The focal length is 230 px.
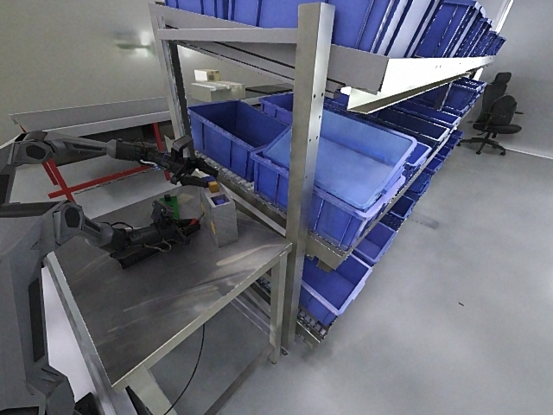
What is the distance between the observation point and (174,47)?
0.86 m

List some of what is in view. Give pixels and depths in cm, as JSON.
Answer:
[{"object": "blue bin", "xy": [346, 221], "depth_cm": 72.2}, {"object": "grey rectangular block", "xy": [220, 214], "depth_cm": 67.7}]

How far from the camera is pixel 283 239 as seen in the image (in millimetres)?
786

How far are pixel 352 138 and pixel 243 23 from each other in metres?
0.54

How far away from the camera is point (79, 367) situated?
508 mm

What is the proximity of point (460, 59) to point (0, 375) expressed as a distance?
5.228ft

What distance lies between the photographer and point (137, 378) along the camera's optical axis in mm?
479

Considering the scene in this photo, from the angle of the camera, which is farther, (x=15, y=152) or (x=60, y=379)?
(x=15, y=152)

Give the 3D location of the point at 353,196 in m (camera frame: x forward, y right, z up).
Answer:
(0.864, 0.285, 0.040)

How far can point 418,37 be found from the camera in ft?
2.05

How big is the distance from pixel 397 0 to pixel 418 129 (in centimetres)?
137.7

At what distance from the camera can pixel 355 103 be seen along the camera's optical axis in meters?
0.55

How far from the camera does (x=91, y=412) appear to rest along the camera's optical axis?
0.43 meters

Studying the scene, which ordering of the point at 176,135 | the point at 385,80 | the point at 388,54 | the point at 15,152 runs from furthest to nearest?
the point at 176,135 > the point at 15,152 > the point at 388,54 > the point at 385,80

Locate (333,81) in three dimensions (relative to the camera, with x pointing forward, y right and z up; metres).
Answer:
(0.525, 0.129, 0.282)

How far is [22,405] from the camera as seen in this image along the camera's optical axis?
0.31 meters

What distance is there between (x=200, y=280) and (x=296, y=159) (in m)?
0.42

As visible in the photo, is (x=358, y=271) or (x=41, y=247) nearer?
(x=41, y=247)
